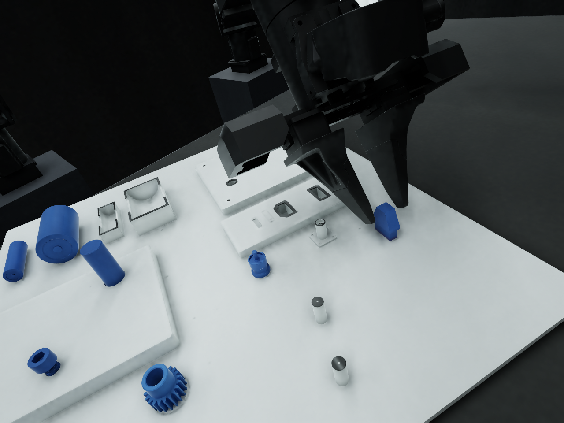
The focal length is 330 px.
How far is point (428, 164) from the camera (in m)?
0.34
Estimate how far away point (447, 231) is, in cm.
25.3
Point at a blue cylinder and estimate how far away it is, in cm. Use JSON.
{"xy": [109, 274], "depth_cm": 25.4}
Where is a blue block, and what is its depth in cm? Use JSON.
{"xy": [384, 227], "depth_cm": 25.2}
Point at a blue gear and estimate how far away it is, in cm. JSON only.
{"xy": [167, 385], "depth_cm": 18.6}
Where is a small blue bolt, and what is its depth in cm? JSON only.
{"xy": [50, 363], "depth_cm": 20.4}
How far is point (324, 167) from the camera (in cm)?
24.8
